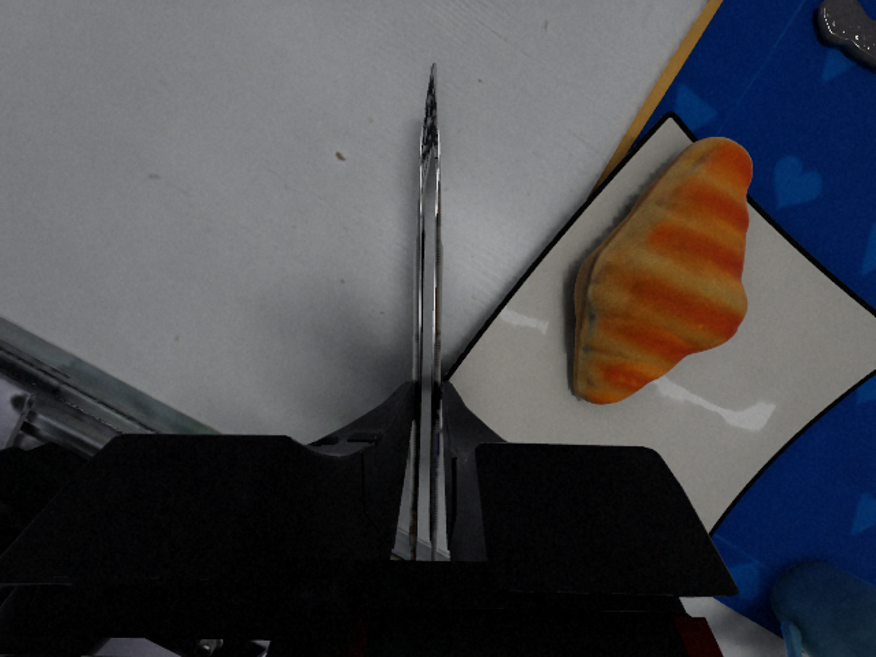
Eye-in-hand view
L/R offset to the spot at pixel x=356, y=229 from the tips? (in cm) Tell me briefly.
4.9 cm to the left.

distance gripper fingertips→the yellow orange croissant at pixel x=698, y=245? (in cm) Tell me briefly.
I'd put it at 14.7 cm.

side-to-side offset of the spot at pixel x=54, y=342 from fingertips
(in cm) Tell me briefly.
Should be 25.5 cm to the left.

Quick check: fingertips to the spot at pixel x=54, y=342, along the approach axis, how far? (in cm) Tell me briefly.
Around 4.8 cm forward.

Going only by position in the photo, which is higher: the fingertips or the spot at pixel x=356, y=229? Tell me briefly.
The spot at pixel x=356, y=229 is higher in the photo.

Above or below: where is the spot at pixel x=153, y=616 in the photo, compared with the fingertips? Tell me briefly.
In the photo, the spot at pixel x=153, y=616 is below the fingertips.

